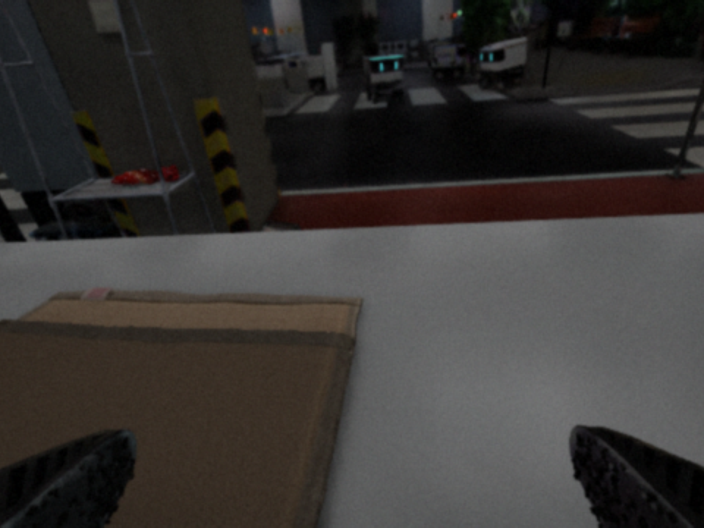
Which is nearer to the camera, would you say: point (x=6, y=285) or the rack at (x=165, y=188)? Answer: Point (x=6, y=285).
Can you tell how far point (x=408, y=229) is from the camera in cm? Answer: 49.0 cm.
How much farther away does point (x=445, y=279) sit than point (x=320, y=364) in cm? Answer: 9.8 cm.
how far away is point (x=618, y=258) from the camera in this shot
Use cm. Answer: 38.9 cm.
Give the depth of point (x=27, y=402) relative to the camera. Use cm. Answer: 29.0 cm.
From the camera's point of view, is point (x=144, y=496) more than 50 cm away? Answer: No.
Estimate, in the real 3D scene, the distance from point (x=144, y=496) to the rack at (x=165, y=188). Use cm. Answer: 175.5 cm.
